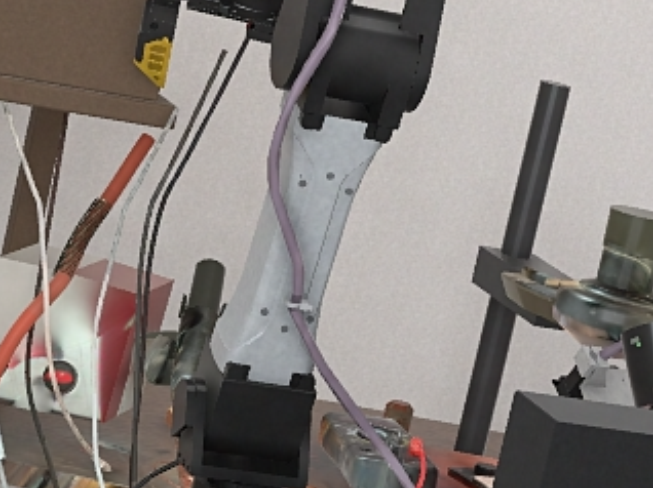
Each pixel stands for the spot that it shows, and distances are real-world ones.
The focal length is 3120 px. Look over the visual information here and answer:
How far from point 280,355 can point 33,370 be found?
382 mm

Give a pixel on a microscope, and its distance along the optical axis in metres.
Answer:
(604,306), 2.395 metres

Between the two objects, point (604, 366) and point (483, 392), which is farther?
point (483, 392)

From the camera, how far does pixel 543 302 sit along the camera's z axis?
2.440 m

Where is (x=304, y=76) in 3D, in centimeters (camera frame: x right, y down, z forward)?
(-1.4, -10.5, 196.5)

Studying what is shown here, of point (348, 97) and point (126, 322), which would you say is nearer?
point (348, 97)

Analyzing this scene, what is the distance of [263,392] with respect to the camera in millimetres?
2068

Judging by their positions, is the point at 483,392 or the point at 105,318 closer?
the point at 105,318

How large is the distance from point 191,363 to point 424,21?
48.0 centimetres

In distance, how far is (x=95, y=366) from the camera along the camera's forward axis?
2.392 metres

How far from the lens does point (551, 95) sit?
256.8cm

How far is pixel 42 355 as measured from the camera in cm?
239.4

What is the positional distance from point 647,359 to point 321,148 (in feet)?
1.225

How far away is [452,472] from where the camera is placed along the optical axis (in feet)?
8.130

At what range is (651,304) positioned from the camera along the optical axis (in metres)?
2.410

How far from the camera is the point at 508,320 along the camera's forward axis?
8.539ft

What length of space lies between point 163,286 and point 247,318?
398 mm

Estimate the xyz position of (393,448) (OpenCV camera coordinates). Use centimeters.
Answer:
(5.1, 15.5, 237.5)
